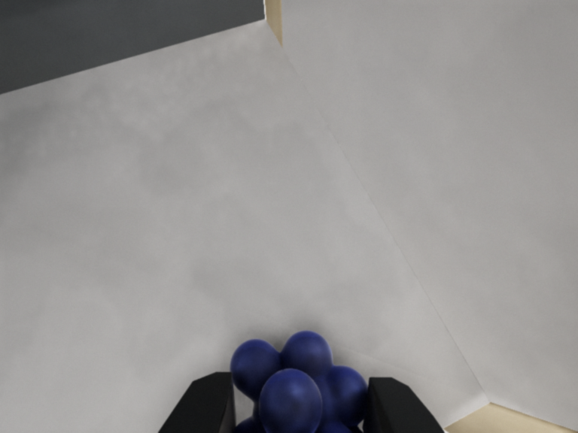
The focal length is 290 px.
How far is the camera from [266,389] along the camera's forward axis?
0.080 meters

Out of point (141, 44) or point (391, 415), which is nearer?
point (391, 415)

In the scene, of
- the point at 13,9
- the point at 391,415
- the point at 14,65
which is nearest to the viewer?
the point at 391,415

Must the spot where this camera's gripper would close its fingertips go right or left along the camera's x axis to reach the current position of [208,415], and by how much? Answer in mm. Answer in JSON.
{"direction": "left", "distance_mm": 24}

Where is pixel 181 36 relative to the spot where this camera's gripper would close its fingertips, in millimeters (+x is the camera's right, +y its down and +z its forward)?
(-72, -170, 89)

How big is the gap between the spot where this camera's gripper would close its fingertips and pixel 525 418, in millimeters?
75

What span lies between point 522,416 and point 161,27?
0.250m

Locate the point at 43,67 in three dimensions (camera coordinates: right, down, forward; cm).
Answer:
(-14.2, -8.6, 16.9)

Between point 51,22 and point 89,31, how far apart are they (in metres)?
0.016

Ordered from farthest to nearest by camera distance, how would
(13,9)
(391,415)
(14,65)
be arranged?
(14,65) → (13,9) → (391,415)

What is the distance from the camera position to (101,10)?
156 millimetres

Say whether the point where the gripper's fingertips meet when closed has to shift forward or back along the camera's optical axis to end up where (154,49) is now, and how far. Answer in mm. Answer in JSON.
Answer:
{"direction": "forward", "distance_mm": 90}

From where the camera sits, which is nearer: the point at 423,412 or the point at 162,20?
the point at 423,412

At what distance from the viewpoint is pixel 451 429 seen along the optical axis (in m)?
0.158

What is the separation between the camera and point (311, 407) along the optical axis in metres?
0.076

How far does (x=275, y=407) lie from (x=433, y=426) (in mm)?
39

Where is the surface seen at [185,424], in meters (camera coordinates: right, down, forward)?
(-0.025, 0.051, 0.072)

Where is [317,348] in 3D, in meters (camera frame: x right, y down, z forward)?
(0.009, 0.042, 0.092)

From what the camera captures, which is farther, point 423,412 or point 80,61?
point 80,61

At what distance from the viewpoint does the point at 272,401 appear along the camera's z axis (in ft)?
0.252

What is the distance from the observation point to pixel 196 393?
8.1 centimetres

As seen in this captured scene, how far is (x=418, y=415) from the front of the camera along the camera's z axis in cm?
7.4

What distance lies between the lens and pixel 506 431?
0.110 meters

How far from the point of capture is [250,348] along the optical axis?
3.68 inches

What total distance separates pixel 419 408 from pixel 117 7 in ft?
0.731

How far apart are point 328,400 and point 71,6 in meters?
0.213
